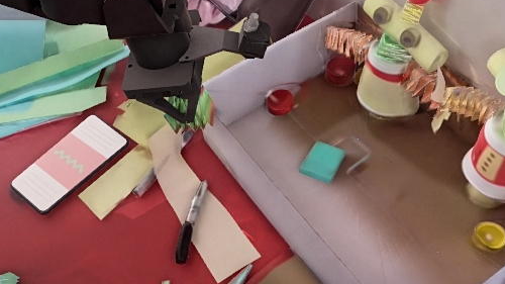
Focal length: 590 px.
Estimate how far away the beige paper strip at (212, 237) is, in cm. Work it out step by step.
True span ≈ 5.5 cm
Edges: (196, 250), (235, 221)
Apparent span = √((235 - 196)² + (250 - 221)²) = 49 px
Depth = focal length · true span / apparent span = 590 · 5.5 / 49 = 66.2 cm
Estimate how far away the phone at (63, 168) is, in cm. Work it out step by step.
True span ≈ 14.5 cm
Edges: (25, 201), (113, 127)
Apparent span = √((113 - 25)² + (201 - 127)²) = 115 px
Depth = focal length · true span / apparent span = 590 · 14.5 / 115 = 74.4 cm
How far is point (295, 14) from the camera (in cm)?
83.0
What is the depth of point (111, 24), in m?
0.503
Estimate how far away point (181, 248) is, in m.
0.653
